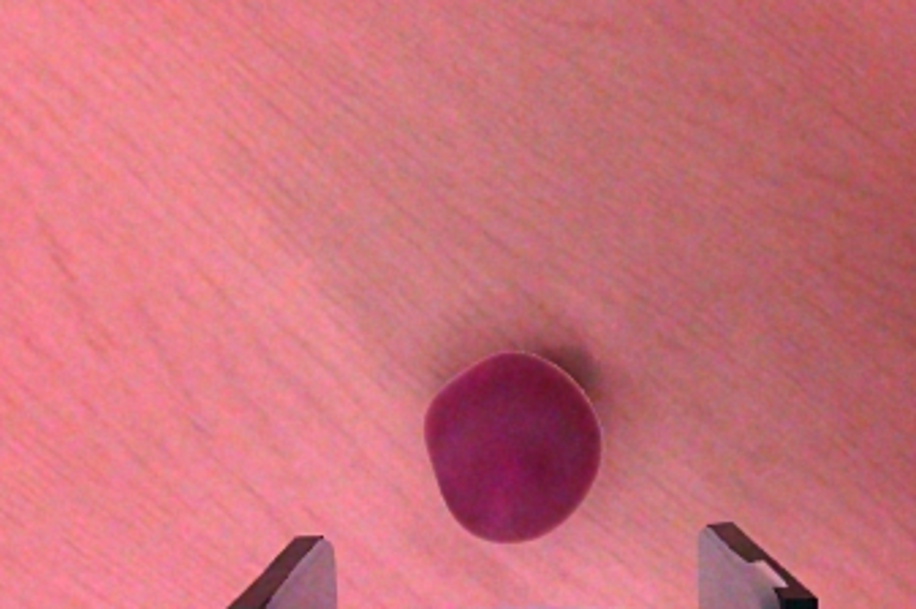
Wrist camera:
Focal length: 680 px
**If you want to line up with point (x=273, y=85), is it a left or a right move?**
My answer: left.

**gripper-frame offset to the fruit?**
The move is 0.4cm to the right, 2.0cm up and 2.8cm forward.

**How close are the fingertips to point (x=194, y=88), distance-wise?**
Looks like 18.7cm.

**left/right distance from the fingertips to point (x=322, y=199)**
It comes to 6.4cm to the left.

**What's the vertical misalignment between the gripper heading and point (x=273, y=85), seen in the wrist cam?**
Move 13.4cm up.

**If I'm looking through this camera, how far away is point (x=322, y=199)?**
Looks like 22.3cm.

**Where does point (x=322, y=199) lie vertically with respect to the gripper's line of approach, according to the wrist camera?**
Moving 9.8cm up aligns it.

